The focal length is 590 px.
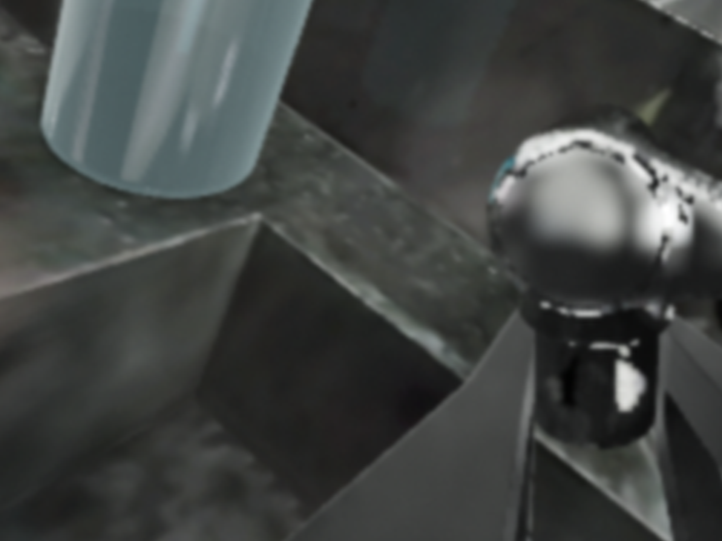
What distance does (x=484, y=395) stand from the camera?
7.1cm

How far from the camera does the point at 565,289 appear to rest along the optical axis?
6.3 cm

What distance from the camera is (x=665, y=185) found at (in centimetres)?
5.5

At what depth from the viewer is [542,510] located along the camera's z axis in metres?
0.232

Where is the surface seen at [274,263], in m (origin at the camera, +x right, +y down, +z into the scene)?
(-0.029, -0.007, 0.278)

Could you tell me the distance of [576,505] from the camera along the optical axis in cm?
22.1

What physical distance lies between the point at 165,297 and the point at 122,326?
0.016 m

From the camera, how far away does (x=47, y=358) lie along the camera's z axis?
24.2 cm

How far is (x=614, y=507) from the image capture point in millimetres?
211

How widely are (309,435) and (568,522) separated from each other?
0.399 feet

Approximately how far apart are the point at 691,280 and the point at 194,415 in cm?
29.7

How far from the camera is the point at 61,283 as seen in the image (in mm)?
221

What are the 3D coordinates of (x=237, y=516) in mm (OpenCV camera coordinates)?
(-41, 99, 298)

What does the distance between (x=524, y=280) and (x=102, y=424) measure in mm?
262

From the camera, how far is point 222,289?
11.45 inches

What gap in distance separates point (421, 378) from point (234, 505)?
0.106 metres

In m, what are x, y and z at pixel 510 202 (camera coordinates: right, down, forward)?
(0.017, -0.008, 0.063)
